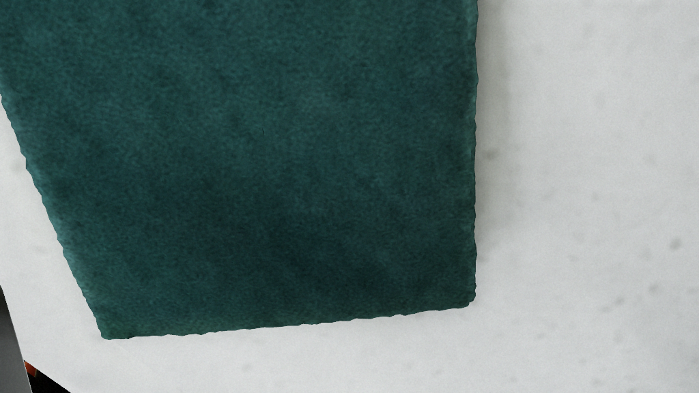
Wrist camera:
i need the depth for the spot at 164,320
=> 138mm
Roughly how far is the spot at 253,81 from the spot at 430,46 in the actual scene?
=> 26mm
Of the spot at 430,46 and the spot at 648,365, which sits deeper in the scene?
=> the spot at 648,365
Which of the spot at 215,226 and the spot at 650,286 is the camera farther from?
=> the spot at 650,286
What depth does the camera see the spot at 253,81 at?
=> 109mm
Quick one: depth of the spot at 110,13?
=> 103mm
What is the direct line distance between the spot at 110,13 and the spot at 650,286?
=> 119mm
